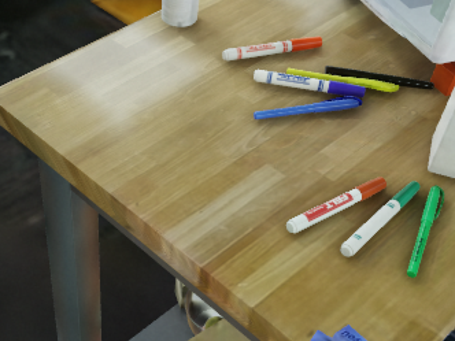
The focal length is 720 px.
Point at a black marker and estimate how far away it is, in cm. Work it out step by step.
Pixel: (402, 81)
Edge pixels: (371, 76), (433, 87)
Size in the image = √((433 - 371)² + (87 - 76)²) = 63 px
Physical size ≈ 7.8 cm
Depth = focal length · physical size / size in the image = 720 · 7.8 / 63 = 89.1 cm
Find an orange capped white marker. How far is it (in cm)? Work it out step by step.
Pixel: (228, 55)
Edge pixels: (222, 55), (291, 46)
Size in the image = √((291 - 222)² + (55 - 46)²) = 70 px
Physical size ≈ 9.5 cm
Depth = focal length · physical size / size in the image = 720 · 9.5 / 70 = 97.7 cm
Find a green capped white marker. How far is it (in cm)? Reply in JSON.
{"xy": [354, 243], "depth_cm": 70.8}
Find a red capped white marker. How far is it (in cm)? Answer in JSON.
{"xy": [333, 207], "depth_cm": 74.2}
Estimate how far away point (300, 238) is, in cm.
72.9
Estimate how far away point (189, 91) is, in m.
0.887
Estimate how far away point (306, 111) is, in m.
0.857
